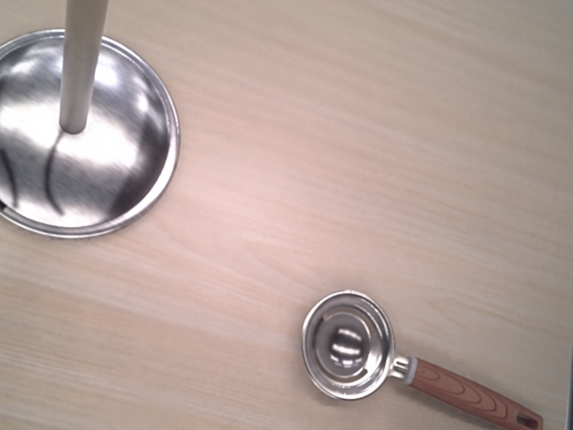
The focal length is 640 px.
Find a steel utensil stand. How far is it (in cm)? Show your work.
Position in the image: (96, 172)
Edge pixels: (4, 41), (127, 226)
Apparent size = sqrt((127 - 4)**2 + (226 - 41)**2) = 222 px
Physical size ~ 14.9 cm
Depth = focal length * physical size / apparent size = 640 * 14.9 / 222 = 43.0 cm
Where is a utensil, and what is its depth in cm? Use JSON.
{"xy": [338, 346], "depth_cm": 45.5}
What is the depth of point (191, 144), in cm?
45.7
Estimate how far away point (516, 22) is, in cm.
55.8
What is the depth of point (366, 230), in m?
0.480
